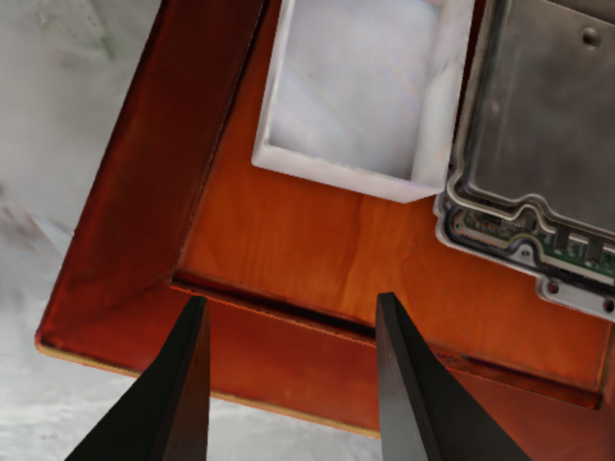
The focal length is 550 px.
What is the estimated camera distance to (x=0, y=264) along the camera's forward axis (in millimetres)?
681

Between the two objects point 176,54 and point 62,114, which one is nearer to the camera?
point 176,54

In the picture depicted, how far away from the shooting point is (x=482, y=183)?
1.092ft

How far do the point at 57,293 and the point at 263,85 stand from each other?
0.173 m

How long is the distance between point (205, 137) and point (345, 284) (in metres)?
0.124

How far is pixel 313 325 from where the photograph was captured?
337 millimetres

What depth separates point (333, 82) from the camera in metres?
0.349

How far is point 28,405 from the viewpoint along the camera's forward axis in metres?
0.675

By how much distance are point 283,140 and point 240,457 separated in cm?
53.6

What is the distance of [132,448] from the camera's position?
0.353ft

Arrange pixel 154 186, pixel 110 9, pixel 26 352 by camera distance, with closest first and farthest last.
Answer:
pixel 154 186
pixel 26 352
pixel 110 9

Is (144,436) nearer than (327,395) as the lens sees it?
Yes

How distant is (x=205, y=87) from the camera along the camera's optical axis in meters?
0.327

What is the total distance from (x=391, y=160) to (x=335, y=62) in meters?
0.072

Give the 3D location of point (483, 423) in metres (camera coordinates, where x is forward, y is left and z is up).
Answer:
(0.115, -0.036, -0.040)

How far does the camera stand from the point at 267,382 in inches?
12.68

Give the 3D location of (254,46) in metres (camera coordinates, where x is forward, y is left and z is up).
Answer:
(0.342, 0.033, 0.115)
